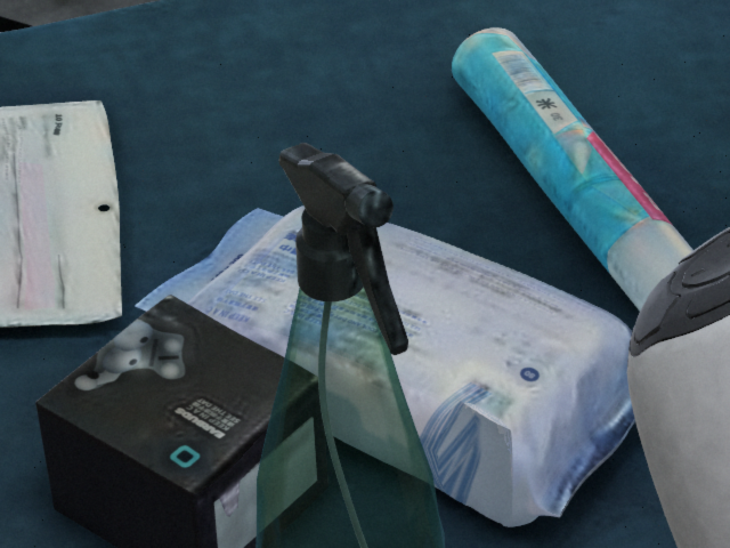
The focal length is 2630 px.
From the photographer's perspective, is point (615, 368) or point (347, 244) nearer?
point (347, 244)

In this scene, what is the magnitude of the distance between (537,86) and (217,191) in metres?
0.199

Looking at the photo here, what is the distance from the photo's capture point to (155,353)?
133.8 cm

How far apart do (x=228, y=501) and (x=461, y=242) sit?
0.285 meters

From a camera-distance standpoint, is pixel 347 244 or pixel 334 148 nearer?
pixel 347 244

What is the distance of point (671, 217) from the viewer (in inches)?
59.86

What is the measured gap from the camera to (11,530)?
4.458 feet

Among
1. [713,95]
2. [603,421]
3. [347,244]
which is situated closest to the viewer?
[347,244]

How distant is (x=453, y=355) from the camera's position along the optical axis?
4.348ft

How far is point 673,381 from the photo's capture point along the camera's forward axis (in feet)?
2.299

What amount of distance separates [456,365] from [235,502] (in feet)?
0.430

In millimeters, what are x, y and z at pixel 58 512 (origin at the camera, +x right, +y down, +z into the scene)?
(-159, 124, 1365)

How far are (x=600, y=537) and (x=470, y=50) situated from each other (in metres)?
0.362

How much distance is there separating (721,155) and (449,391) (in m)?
0.326

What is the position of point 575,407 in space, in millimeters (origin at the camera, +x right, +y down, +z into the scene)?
(106, 67, 1325)

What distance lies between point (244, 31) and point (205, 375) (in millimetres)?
400

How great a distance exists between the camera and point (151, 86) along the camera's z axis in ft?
5.348

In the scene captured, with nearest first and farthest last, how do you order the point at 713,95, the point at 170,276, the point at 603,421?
the point at 603,421 → the point at 170,276 → the point at 713,95

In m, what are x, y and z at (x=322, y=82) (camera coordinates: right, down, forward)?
(-0.026, -0.118, 1.626)

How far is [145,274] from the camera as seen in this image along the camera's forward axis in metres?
1.501

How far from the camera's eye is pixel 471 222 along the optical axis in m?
1.524

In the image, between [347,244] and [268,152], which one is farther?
[268,152]

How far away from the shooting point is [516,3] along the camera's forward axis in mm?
1679
